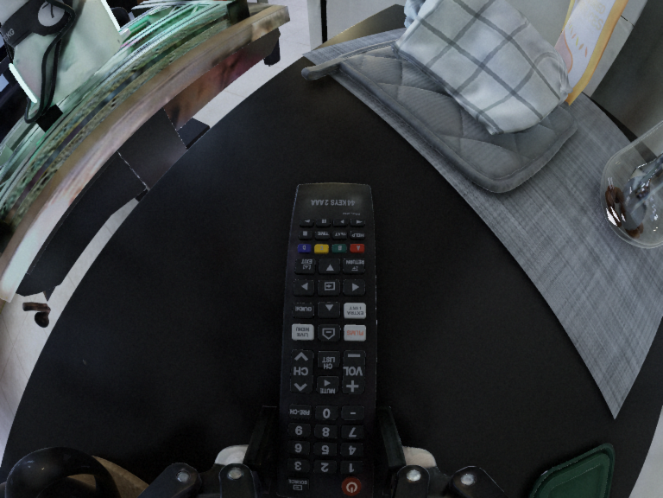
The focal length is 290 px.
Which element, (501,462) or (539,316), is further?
(539,316)

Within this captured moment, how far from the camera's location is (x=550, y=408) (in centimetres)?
13.1

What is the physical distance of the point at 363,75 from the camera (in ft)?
0.752

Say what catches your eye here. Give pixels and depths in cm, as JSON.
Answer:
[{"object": "white checkered cloth", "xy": [514, 60], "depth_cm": 17.2}, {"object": "black remote", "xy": [324, 318], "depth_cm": 13.0}]

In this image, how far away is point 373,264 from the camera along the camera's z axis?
0.140m

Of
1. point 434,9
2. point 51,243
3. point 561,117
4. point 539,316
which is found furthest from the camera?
point 51,243

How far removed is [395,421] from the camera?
137mm

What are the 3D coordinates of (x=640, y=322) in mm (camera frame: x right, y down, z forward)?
(269, 64, 143)

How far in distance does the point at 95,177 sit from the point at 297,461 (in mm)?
400

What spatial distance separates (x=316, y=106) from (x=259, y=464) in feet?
0.816

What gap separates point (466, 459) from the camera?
0.408 feet

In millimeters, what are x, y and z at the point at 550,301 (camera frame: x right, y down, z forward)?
(149, 36, 157)

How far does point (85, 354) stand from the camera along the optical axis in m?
0.149

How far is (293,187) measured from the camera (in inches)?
7.73

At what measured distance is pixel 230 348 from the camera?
0.507 feet

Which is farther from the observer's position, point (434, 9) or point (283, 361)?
point (434, 9)

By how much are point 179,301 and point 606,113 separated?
1.808ft
